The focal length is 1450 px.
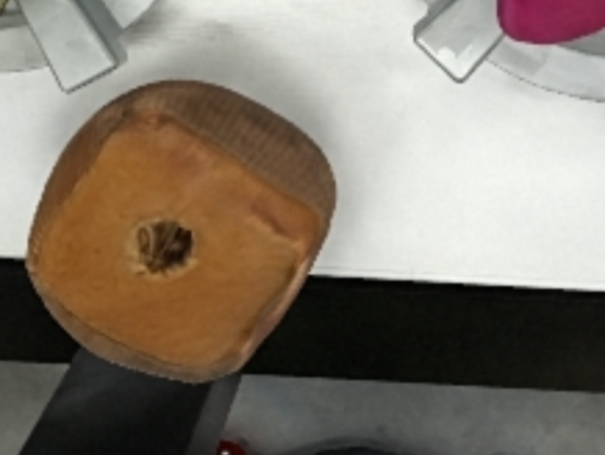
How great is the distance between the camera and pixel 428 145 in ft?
1.30

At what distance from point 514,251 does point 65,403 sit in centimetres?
40.7

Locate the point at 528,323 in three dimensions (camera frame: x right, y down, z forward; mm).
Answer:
(135, 57, 860)

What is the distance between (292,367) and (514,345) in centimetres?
13.6

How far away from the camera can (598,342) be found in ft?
2.82

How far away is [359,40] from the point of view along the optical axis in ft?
1.27

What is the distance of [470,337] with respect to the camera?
86.8 centimetres

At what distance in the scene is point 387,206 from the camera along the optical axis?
40.4 cm

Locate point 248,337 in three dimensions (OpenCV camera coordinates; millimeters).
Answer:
(-14, 28, 369)

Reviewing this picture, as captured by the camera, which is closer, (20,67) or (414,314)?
(20,67)

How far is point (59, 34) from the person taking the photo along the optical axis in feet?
1.22

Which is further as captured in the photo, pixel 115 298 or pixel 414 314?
pixel 414 314

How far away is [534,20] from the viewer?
31.9 cm

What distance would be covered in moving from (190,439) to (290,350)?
17.0cm

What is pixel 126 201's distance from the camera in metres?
0.35

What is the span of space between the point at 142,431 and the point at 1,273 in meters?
0.21
